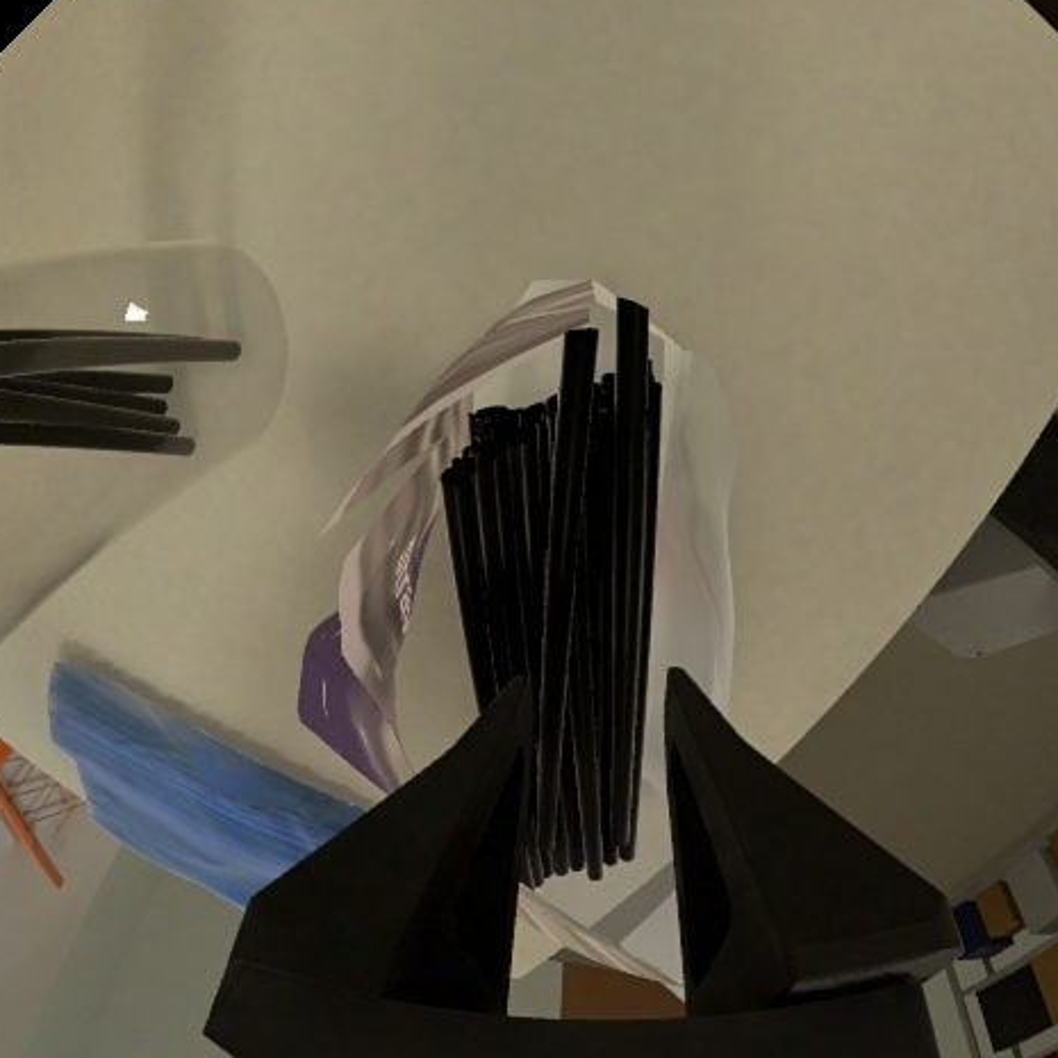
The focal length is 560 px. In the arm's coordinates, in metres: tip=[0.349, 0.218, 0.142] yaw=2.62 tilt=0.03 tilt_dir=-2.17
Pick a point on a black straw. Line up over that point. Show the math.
Black straw: at (558, 635)
Where the gripper would land: (600, 546)
Offset right in the picture: about -0.014 m
Offset up in the picture: about -0.024 m
Picture right, in the arm's axes = (cos(yaw), sin(yaw)) = (cos(2.62), sin(2.62)) = (-0.867, 0.498)
Picture up, in the arm's axes = (-sin(yaw), cos(yaw)) = (-0.498, -0.867)
Move = offset right * picture right + offset up * picture up = -0.014 * (-0.867, 0.498) + (-0.024) * (-0.498, -0.867) = (0.024, 0.014) m
New position = tip + move = (0.349, 0.218) + (0.024, 0.014) = (0.373, 0.232) m
Length of the move = sqrt(0.024^2 + 0.014^2) = 0.028 m
Already lined up (within 0.02 m)? 0.028 >= 0.02, so no
